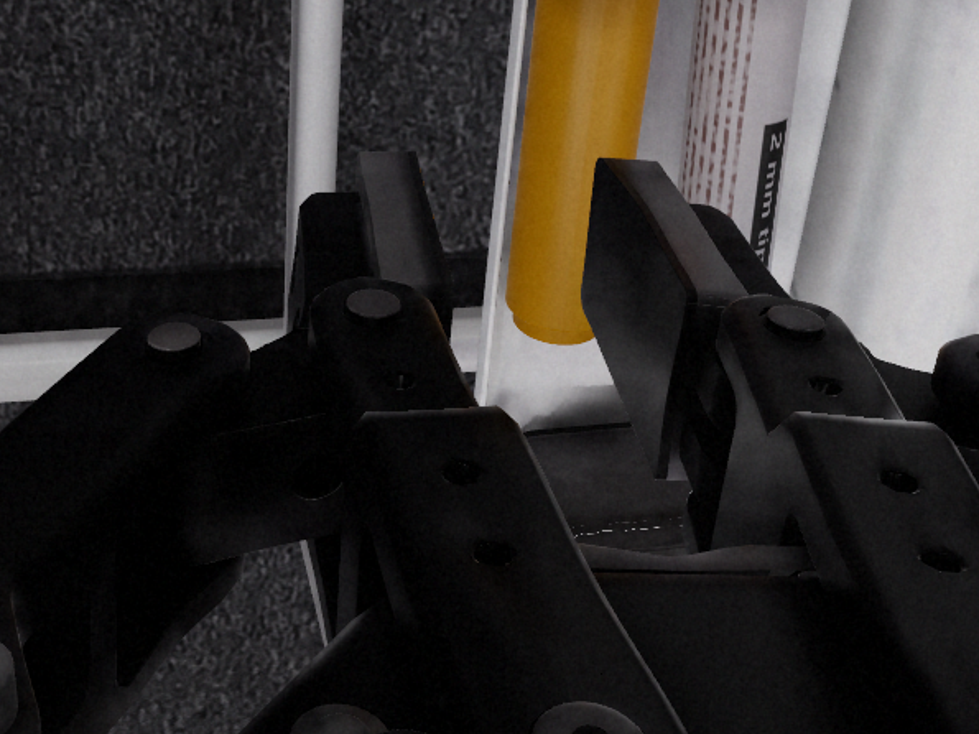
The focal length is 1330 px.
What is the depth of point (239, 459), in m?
0.12
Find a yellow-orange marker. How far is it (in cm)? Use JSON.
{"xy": [604, 2], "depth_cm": 21.2}
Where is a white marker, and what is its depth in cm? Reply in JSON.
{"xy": [741, 162], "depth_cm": 23.0}
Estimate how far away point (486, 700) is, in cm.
7.2
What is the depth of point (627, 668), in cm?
7.5
